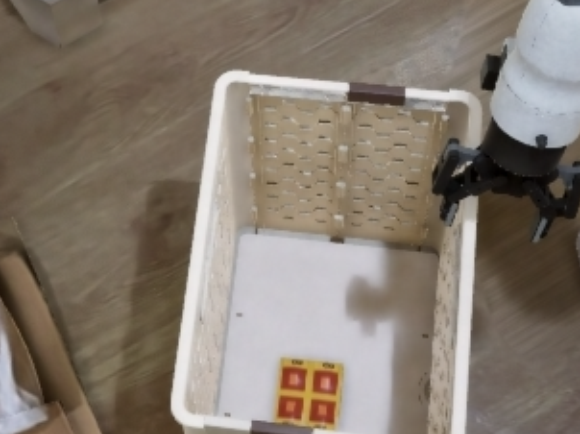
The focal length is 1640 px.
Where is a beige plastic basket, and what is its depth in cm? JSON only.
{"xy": [231, 344], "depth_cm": 213.4}
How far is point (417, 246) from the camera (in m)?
2.17
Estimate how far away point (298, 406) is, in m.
2.07
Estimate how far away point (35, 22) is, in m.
2.44
